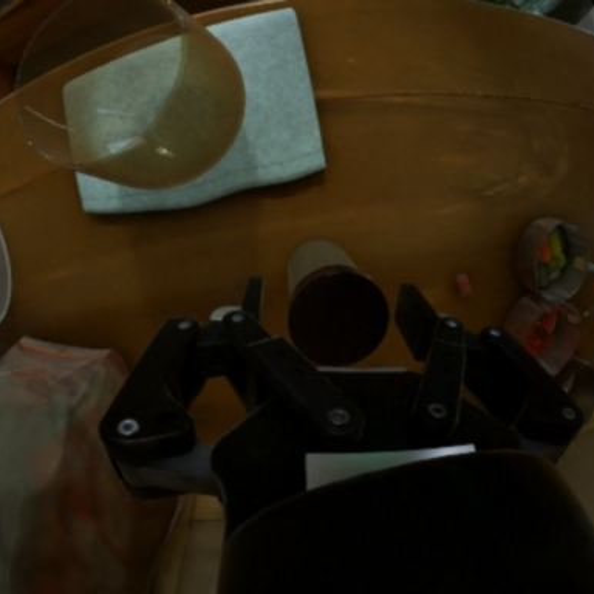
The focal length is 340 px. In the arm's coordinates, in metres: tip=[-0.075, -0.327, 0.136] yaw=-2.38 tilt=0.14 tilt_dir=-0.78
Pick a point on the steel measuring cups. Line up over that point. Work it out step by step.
Steel measuring cups: at (526, 256)
Going straight down, the gripper lands at: (319, 268)
Gap right in the picture ≈ 0.155 m
Gap up in the picture ≈ 0.022 m
Picture right, in the arm's axes = (cos(yaw), sin(yaw)) = (cos(-2.38), sin(-2.38)) = (-0.724, -0.690)
Picture up, in the arm's axes = (-sin(yaw), cos(yaw)) = (0.690, -0.724)
Move = gap right * picture right + gap up * picture up = 0.155 * (-0.724, -0.690) + 0.022 * (0.690, -0.724) = (-0.097, -0.123) m
Target = tip + move = (-0.075, -0.327) + (-0.097, -0.123) = (-0.172, -0.450) m
Distance to move = sqrt((-0.097)^2 + (-0.123)^2) = 0.157 m
Lined up before moving (within 0.02 m)? 0.157 >= 0.02, so no
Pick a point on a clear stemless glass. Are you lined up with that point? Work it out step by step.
Clear stemless glass: at (141, 59)
Going straight down, the gripper lands at: (319, 268)
Gap right in the picture ≈ -0.108 m
Gap up in the picture ≈ 0.128 m
Picture right, in the arm's axes = (cos(yaw), sin(yaw)) = (cos(-2.38), sin(-2.38)) = (-0.724, -0.690)
Picture up, in the arm's axes = (-sin(yaw), cos(yaw)) = (0.690, -0.724)
Move = gap right * picture right + gap up * picture up = -0.108 * (-0.724, -0.690) + 0.128 * (0.690, -0.724) = (0.167, -0.018) m
Target = tip + move = (-0.075, -0.327) + (0.167, -0.018) = (0.092, -0.345) m
Distance to move = sqrt(0.167^2 + (-0.018)^2) = 0.168 m
Lined up (within 0.02 m)? 0.168 >= 0.02, so no
